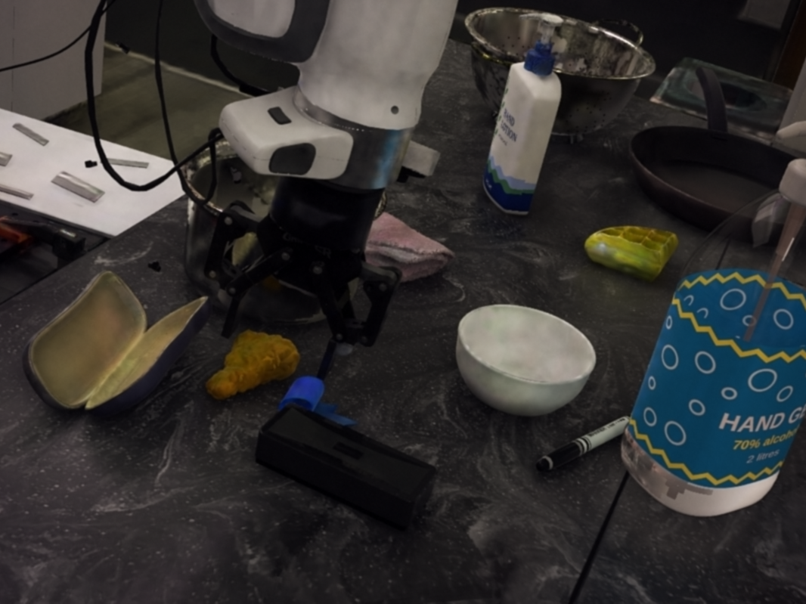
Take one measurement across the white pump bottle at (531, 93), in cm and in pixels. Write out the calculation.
Real size ≈ 21.4 cm
Opposite edges: (505, 213), (549, 13)
Apparent size = √((549 - 505)² + (213 - 13)²) = 205 px
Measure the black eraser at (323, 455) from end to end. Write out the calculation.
Real size ≈ 12.7 cm
Opposite edges: (261, 427), (426, 502)
Apparent size = √((426 - 261)² + (502 - 427)²) = 181 px
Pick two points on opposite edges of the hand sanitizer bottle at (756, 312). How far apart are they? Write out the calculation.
Real size ≈ 24.2 cm
Opposite edges: (669, 508), (804, 206)
Apparent size = √((804 - 669)² + (508 - 206)²) = 331 px
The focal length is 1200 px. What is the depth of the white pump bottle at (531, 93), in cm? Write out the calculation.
Distance from the camera = focal length × real size / apparent size = 1200 × 21.4 / 205 = 125.3 cm
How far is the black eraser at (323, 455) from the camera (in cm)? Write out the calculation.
Distance from the camera = focal length × real size / apparent size = 1200 × 12.7 / 181 = 84.2 cm
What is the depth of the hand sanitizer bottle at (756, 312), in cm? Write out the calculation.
Distance from the camera = focal length × real size / apparent size = 1200 × 24.2 / 331 = 87.7 cm
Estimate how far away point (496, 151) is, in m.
1.316
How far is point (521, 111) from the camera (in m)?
1.260
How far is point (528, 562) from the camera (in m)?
0.820
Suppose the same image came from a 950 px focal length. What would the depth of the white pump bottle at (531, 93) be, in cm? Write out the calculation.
Distance from the camera = focal length × real size / apparent size = 950 × 21.4 / 205 = 99.2 cm
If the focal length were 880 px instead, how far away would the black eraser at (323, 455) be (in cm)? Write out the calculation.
Distance from the camera = focal length × real size / apparent size = 880 × 12.7 / 181 = 61.7 cm
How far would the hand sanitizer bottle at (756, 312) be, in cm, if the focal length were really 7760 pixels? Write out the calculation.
Distance from the camera = focal length × real size / apparent size = 7760 × 24.2 / 331 = 567.3 cm
